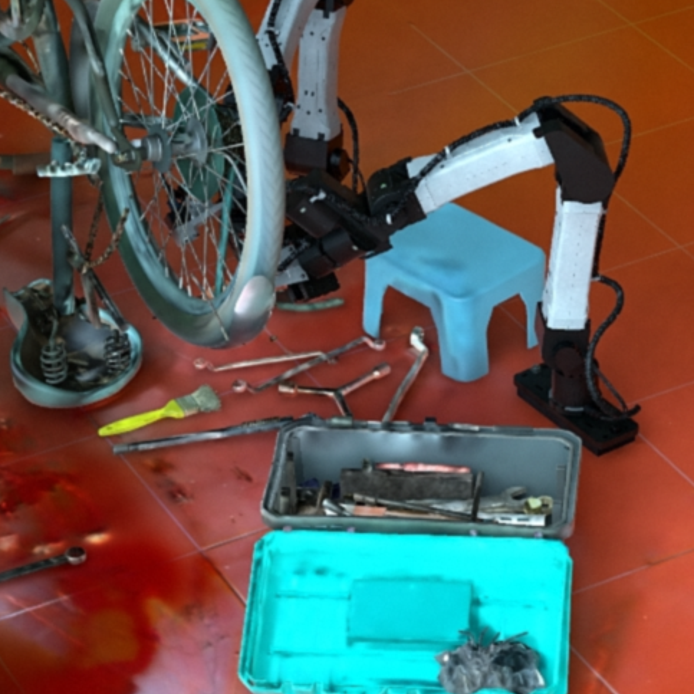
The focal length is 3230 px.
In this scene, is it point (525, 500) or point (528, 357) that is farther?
point (528, 357)

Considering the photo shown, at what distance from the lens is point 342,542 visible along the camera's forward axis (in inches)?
156.96

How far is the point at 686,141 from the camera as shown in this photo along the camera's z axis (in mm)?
4964

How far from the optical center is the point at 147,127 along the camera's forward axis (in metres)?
3.991

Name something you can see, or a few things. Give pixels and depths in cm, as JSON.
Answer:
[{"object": "dark grey metal rod", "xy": [272, 423], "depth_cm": 433.2}, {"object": "bent silver rod", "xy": [397, 398], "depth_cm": 437.1}]

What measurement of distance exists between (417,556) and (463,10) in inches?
62.47

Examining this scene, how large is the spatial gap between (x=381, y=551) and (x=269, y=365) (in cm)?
56.5

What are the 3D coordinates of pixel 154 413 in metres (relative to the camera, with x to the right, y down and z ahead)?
(-0.261, 0.090, 4.379)

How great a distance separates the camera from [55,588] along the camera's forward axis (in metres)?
4.077

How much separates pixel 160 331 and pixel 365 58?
84.3 cm

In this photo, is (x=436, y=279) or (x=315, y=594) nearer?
(x=315, y=594)

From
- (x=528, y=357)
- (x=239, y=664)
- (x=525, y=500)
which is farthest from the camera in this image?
(x=528, y=357)

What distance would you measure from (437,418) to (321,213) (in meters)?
0.400

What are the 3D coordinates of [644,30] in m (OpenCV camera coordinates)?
(0.485, -0.515, 5.267)

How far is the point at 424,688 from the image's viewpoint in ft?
12.690

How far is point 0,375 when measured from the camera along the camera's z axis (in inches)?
176.46

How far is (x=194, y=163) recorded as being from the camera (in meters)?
4.000

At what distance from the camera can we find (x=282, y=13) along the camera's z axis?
4.477 metres
